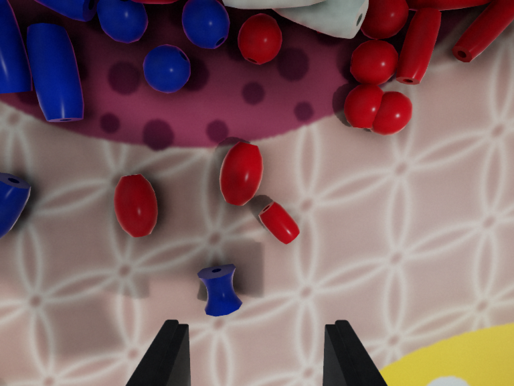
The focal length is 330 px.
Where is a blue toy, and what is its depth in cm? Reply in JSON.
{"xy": [221, 302], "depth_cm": 13.0}
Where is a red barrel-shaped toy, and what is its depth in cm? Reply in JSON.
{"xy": [238, 180], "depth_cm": 12.0}
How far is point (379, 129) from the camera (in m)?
0.121
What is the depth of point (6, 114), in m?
0.129
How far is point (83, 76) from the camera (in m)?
0.127
